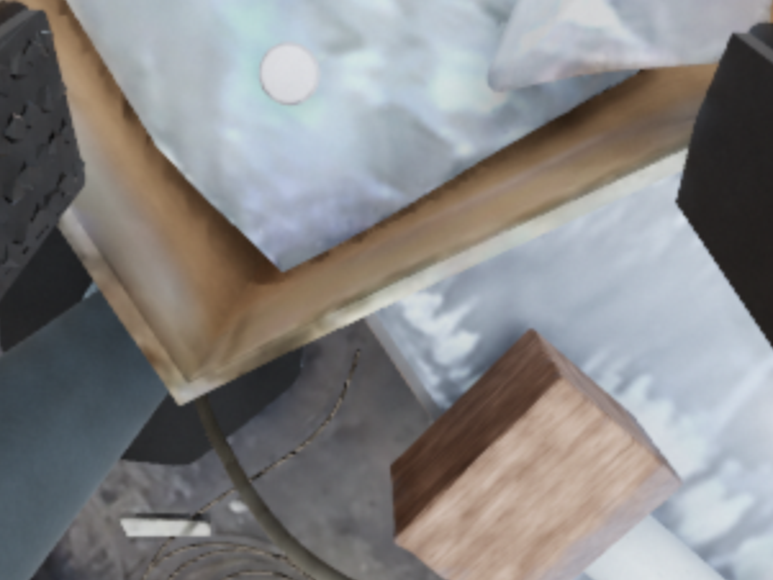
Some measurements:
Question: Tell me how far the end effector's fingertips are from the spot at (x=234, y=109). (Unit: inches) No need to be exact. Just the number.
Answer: 4

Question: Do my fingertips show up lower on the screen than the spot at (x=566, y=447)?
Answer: no

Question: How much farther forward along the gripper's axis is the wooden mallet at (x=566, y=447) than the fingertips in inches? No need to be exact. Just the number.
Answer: 3

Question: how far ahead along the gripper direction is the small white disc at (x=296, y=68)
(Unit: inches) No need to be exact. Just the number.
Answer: 4

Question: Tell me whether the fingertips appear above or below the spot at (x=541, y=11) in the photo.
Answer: below

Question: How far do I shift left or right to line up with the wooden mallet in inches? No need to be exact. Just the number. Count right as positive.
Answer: +3

